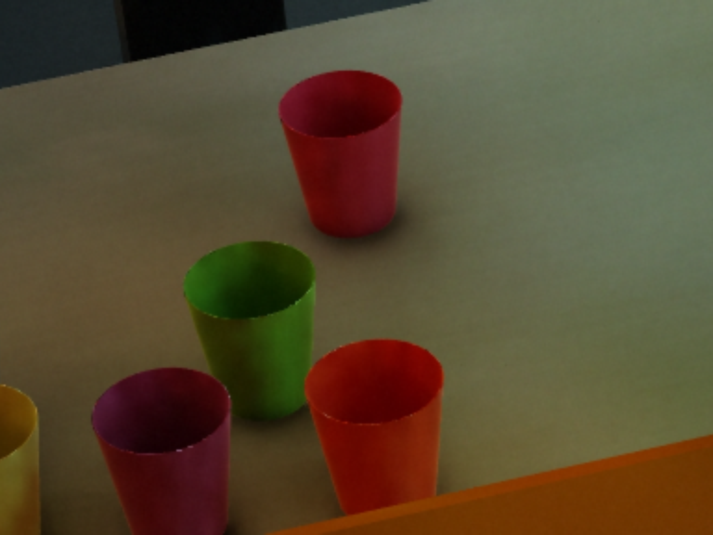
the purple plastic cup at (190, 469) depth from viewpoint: 179 centimeters
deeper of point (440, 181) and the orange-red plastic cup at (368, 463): Point (440, 181)
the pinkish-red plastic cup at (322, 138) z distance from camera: 201 centimeters
